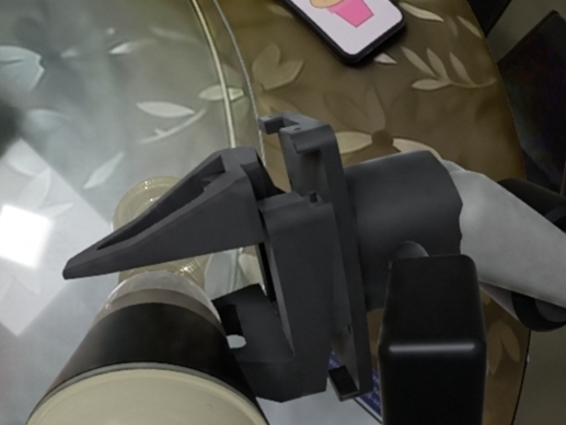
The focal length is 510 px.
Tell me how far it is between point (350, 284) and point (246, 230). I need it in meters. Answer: ~0.041 m.
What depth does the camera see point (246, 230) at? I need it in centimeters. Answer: ~15.6 cm.
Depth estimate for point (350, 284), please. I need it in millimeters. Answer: ~169 mm.
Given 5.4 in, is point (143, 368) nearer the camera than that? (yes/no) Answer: Yes.
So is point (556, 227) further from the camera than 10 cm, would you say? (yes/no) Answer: Yes.
